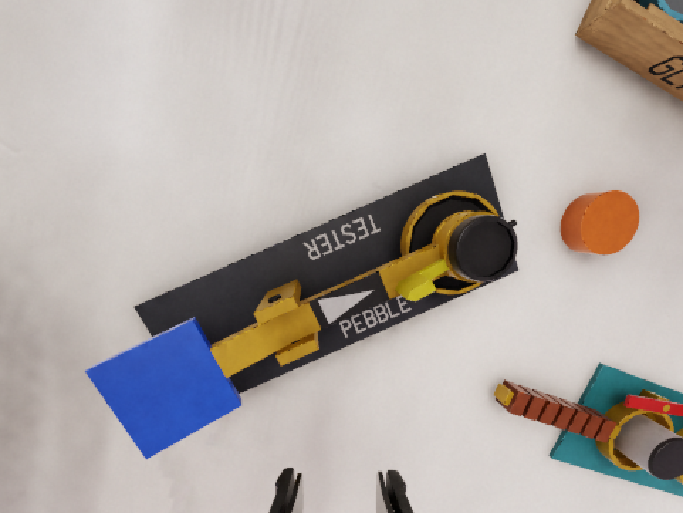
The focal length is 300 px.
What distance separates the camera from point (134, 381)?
111mm

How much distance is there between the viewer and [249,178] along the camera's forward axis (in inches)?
6.64

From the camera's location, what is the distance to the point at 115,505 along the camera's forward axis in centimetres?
17.8

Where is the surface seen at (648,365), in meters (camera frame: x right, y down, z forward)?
(0.215, 0.079, 0.207)

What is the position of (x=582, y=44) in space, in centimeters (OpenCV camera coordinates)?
(13.2, -11.3, 18.0)

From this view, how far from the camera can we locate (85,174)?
160 mm

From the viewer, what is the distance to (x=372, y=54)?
169 mm

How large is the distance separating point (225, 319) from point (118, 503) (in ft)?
0.491

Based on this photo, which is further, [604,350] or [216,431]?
[604,350]

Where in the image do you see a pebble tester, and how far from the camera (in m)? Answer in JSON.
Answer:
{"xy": [193, 351], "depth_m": 0.117}

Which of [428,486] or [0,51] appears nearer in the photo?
[0,51]

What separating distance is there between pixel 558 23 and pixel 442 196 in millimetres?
122

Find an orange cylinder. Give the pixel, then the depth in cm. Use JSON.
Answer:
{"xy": [585, 233], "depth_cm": 17.5}

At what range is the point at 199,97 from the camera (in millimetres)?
163

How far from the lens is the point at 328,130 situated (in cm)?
17.1

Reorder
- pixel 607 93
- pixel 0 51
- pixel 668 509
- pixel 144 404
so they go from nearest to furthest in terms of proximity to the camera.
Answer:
pixel 144 404
pixel 0 51
pixel 607 93
pixel 668 509

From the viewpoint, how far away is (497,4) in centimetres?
17.3

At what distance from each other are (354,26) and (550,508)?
0.345m

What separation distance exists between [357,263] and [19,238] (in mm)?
177
